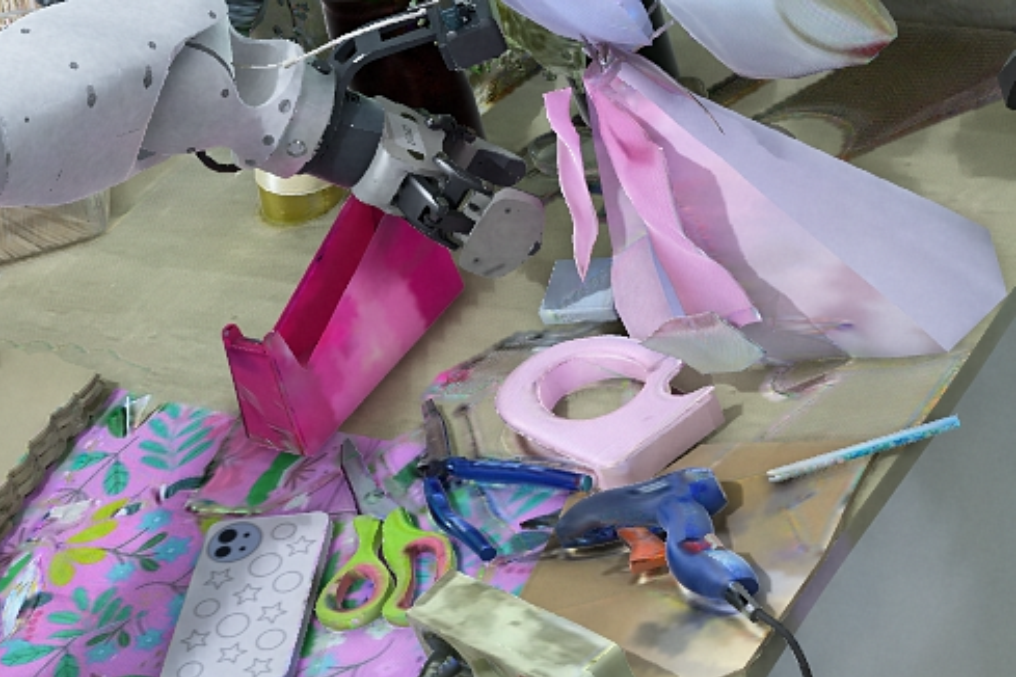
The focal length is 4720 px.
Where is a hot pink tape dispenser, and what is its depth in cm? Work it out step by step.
Pixel: (377, 320)
Opposite edges: (292, 294), (384, 377)
Apparent size = √((384 - 292)² + (377 - 294)²) = 124 px
True size ≈ 7.7 cm
Depth = focal length × true size / apparent size = 4720 × 7.7 / 124 = 293.1 cm
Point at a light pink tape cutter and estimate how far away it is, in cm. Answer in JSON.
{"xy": [653, 443], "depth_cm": 276.8}
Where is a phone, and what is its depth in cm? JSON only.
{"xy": [262, 574], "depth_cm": 282.2}
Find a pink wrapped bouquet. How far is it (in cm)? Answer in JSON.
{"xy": [746, 244], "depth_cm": 278.2}
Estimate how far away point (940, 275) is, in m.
2.788
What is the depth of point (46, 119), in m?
2.666
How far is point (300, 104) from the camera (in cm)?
280.9
